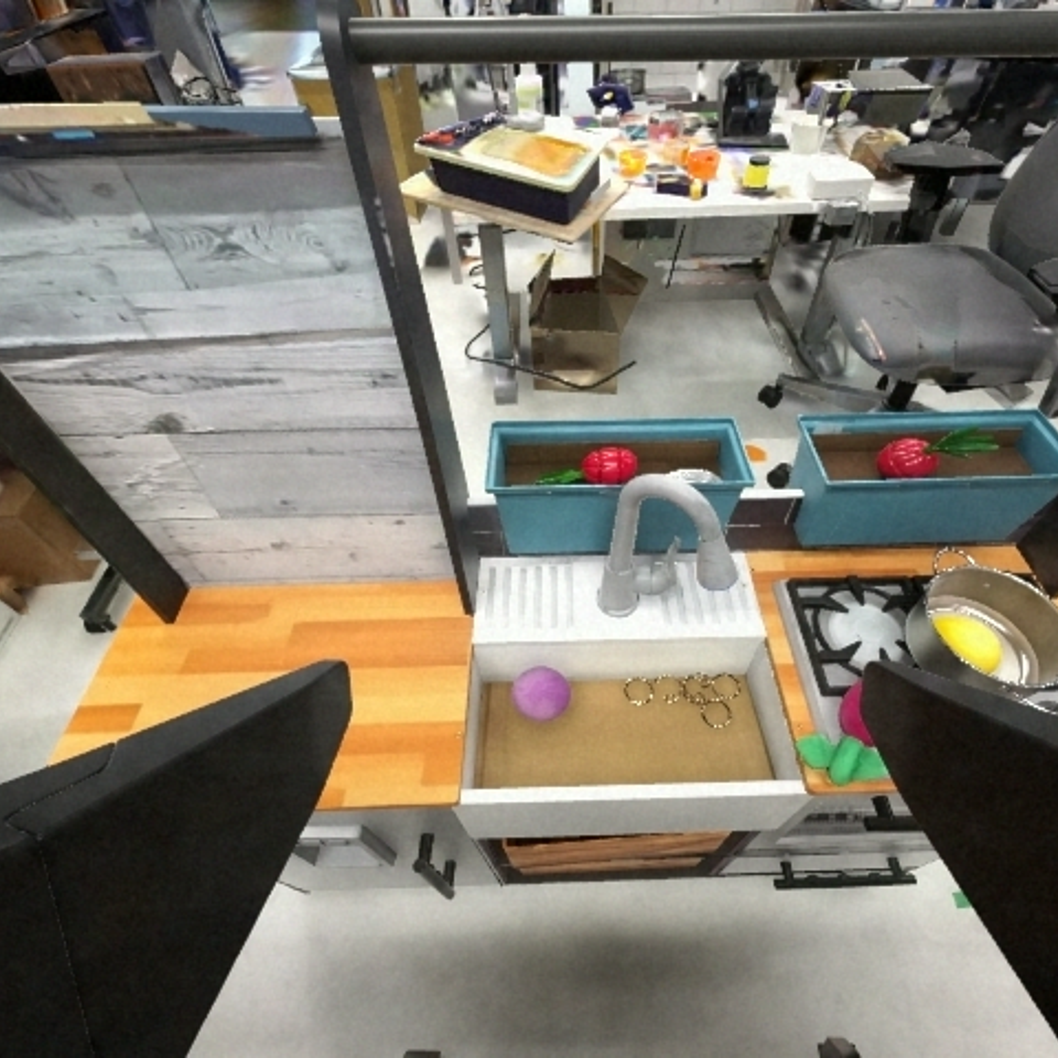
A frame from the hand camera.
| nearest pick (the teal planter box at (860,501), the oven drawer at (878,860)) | teal planter box |
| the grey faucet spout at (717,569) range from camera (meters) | 0.506 |
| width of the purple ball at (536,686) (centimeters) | 6.8 |
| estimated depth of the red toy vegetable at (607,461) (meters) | 0.589 |
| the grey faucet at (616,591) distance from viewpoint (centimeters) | 62.1 |
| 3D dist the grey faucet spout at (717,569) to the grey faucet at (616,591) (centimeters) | 14.3 |
